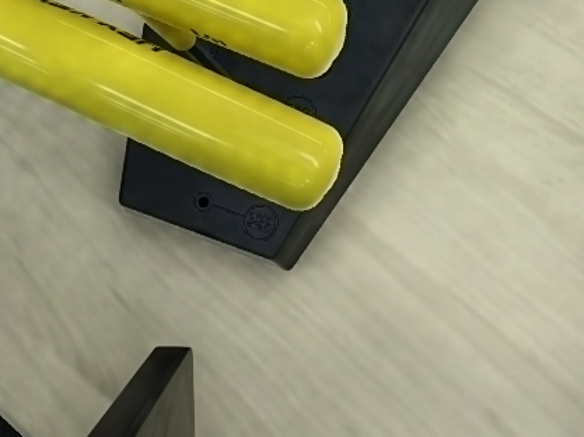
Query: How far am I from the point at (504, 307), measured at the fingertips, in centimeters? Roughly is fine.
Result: roughly 7cm
